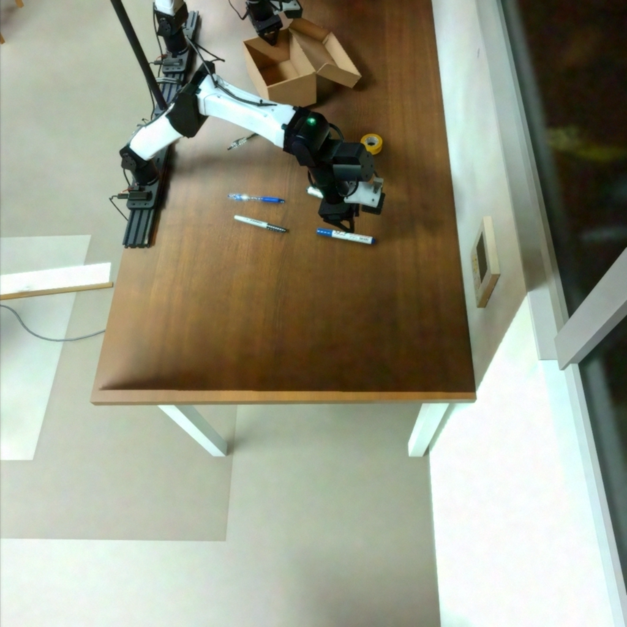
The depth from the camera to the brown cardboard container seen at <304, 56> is five feet.
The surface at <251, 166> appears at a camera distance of four feet.
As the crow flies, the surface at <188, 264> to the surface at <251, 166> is one foot.
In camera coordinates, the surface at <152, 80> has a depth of four feet.
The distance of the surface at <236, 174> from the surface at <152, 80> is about one foot.
